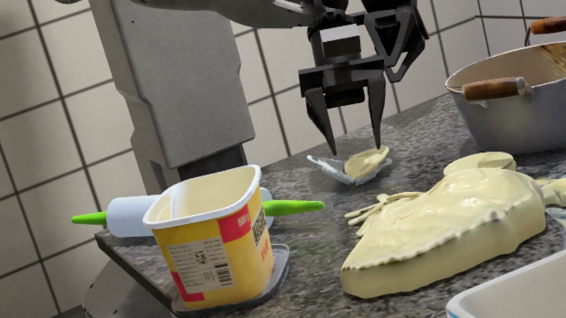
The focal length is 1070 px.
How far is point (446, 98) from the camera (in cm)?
149.6
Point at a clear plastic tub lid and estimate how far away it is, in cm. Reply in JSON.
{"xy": [280, 250], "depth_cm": 110.4}
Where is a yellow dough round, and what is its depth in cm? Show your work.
Pixel: (357, 162)
Endpoints: (344, 170), (385, 156)
Size in pixels = sqrt((385 - 344)^2 + (170 - 156)^2) = 43 px
True size ≈ 5.1 cm
Distance from the camera = focal length * true size / size in pixels = 1070 * 5.1 / 43 = 126.9 cm
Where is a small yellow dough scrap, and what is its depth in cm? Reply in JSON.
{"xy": [553, 193], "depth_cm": 102.7}
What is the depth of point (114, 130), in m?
3.083
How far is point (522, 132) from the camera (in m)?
1.169
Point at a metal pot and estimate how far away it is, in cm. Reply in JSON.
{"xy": [523, 120], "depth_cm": 115.9}
